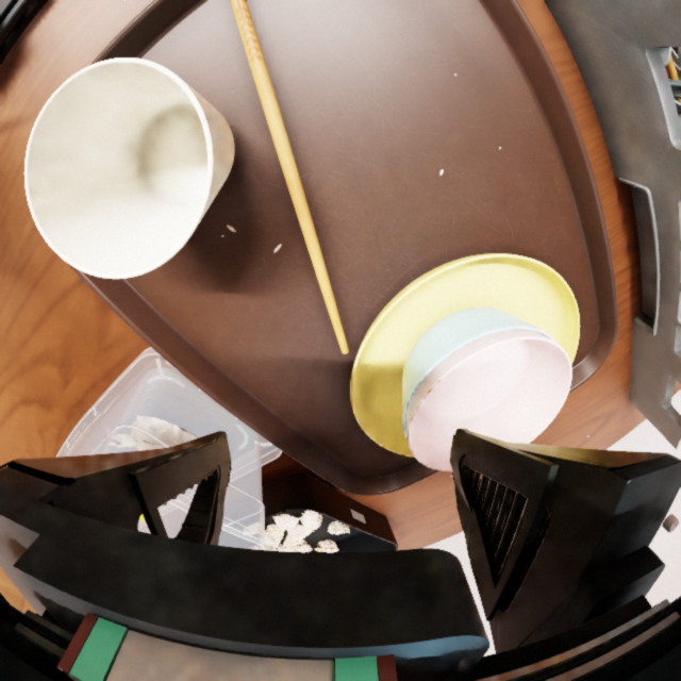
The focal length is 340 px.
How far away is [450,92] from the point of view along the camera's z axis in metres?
0.144

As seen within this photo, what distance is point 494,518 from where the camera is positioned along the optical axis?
0.078 metres

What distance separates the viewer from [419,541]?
1.492 feet

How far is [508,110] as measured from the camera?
0.149 meters

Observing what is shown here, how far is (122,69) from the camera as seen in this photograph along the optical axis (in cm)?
6.8

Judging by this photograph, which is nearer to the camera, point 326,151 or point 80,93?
point 80,93

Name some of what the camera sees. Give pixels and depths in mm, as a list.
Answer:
- wooden chopstick [246, 15]: 107 mm
- white cup [138, 162]: 143 mm
- light blue bowl [462, 321]: 195 mm

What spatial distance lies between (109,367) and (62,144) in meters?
0.187

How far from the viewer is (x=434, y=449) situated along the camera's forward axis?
0.232m

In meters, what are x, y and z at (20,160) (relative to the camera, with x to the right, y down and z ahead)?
(-0.208, -0.117, 0.128)

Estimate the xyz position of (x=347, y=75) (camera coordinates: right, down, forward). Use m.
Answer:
(0.004, -0.136, 0.137)

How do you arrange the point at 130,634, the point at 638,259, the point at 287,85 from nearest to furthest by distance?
the point at 130,634 → the point at 287,85 → the point at 638,259

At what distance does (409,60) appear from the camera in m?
0.133

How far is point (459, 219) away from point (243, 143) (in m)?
0.130

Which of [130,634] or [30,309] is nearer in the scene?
[130,634]

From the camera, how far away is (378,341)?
22.7 centimetres

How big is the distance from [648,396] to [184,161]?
1.572 ft
